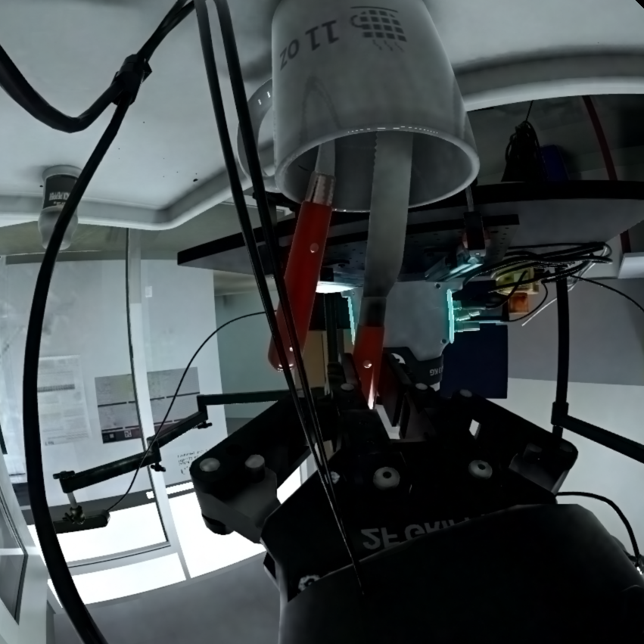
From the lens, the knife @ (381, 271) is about 145mm away.
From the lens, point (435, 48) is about 87mm away.
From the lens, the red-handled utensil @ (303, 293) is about 151mm away.
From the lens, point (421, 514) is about 68mm away.
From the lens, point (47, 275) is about 78mm away.
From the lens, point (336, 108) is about 83mm away.
